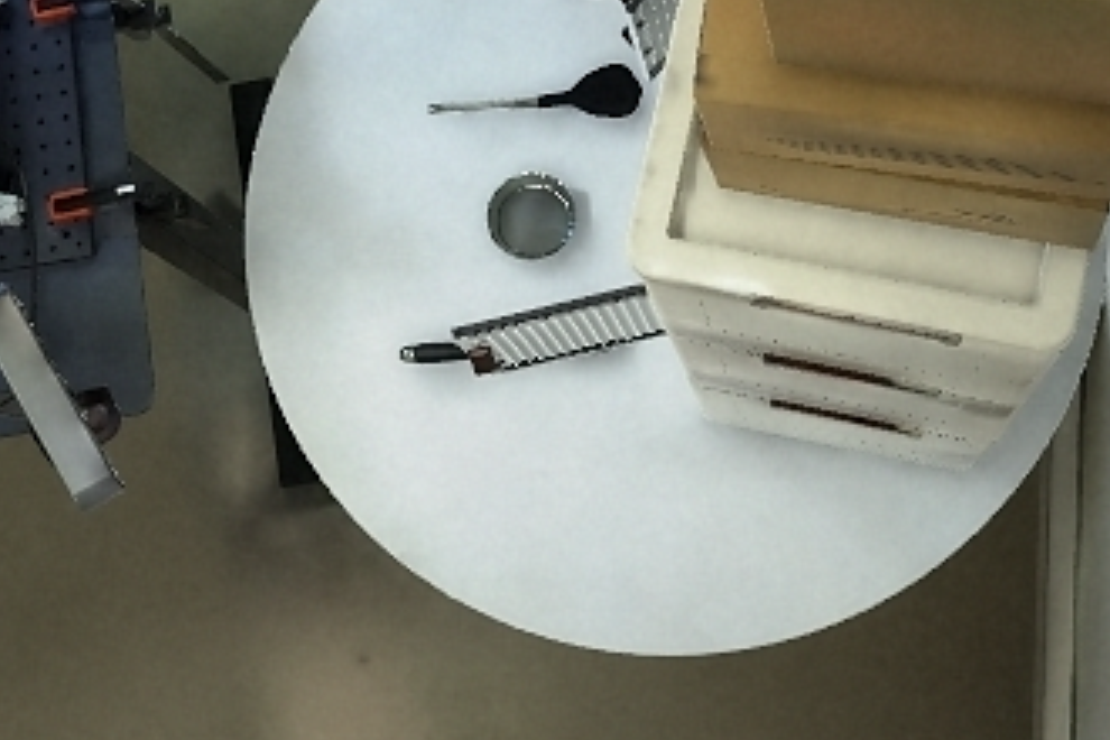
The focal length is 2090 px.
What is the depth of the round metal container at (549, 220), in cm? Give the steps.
Physical span ≈ 9.2 cm
Opposite edges: (531, 172), (531, 259)
Span in pixels = 259 - 172 = 87 px
Distance = focal length * physical span / span in pixels = 2090 * 9.2 / 87 = 221.0 cm
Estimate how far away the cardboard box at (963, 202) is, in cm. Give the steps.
Physical span ≈ 24.2 cm
Opposite edges: (706, 156), (1102, 227)
Span in pixels = sqrt((1102 - 706)^2 + (227 - 156)^2) = 402 px
Distance = focal length * physical span / span in pixels = 2090 * 24.2 / 402 = 125.8 cm
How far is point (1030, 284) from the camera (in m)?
1.335
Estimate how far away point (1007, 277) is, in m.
1.338
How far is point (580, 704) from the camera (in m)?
2.837
